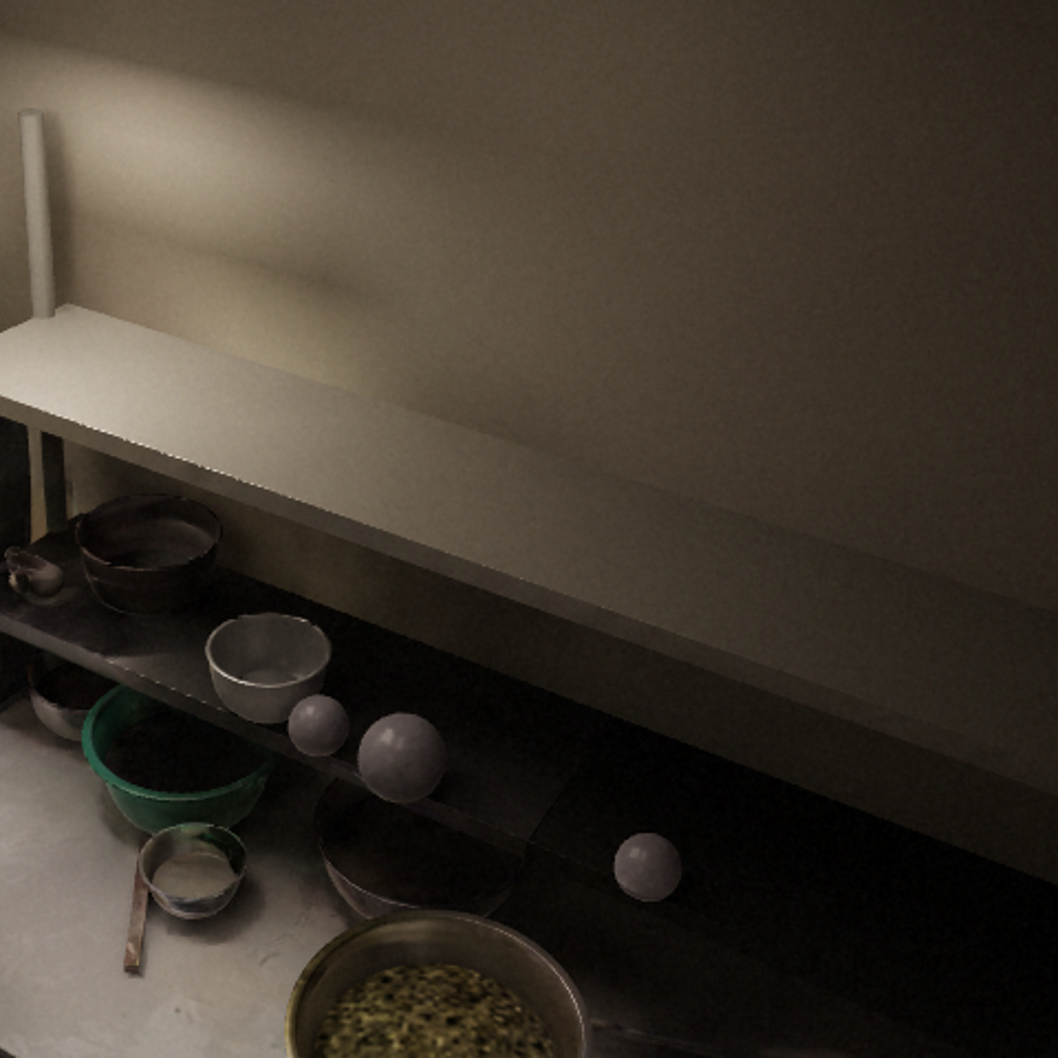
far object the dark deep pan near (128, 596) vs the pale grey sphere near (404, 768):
The dark deep pan.
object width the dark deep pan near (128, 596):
0.24 m.
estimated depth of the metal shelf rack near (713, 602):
1.87 m.
